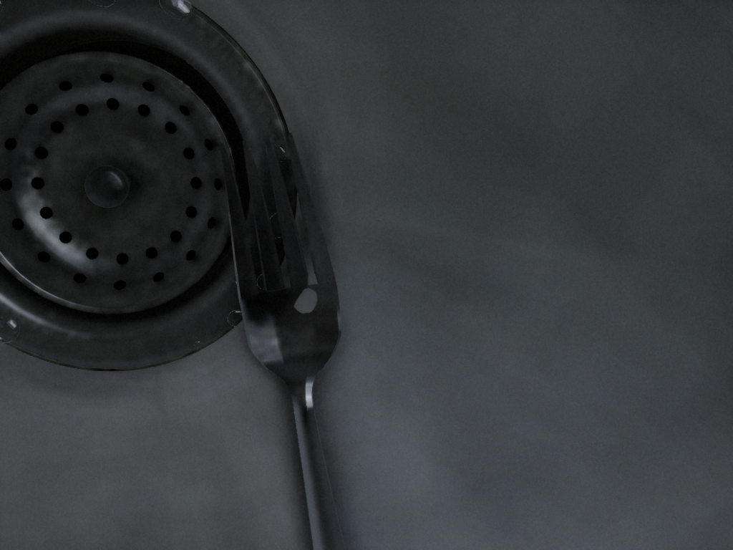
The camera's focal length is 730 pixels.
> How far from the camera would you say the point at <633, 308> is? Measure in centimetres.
21.5
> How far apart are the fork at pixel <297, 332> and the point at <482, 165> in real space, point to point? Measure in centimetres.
7.2
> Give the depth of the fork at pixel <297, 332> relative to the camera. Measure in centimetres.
21.7
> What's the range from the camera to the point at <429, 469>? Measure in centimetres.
22.7
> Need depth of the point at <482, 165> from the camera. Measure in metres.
0.204
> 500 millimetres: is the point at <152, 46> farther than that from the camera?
No
